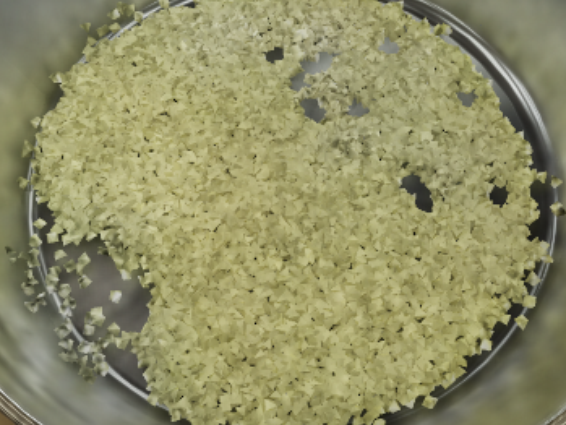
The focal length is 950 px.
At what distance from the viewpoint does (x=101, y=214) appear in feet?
0.524

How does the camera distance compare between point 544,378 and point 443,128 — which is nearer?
point 544,378

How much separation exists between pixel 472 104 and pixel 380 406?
58 mm

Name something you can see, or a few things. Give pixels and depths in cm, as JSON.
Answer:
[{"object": "couscous", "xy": [454, 216], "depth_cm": 15.9}]

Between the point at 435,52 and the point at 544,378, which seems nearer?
the point at 544,378

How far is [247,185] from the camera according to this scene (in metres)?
0.162

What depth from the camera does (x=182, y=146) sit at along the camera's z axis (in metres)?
0.165

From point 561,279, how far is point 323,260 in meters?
0.038

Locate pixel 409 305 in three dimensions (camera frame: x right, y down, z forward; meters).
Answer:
(0.021, 0.015, 0.156)

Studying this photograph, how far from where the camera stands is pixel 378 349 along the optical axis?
14.9 centimetres

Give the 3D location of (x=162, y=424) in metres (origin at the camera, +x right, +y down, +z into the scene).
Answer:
(-0.018, 0.032, 0.145)

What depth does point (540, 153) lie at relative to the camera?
0.168m

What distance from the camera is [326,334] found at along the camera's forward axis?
150 mm

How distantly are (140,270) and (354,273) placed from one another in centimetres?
3.6

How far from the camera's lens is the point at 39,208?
16.5cm

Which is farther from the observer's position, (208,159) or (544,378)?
(208,159)

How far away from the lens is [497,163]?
0.163 metres
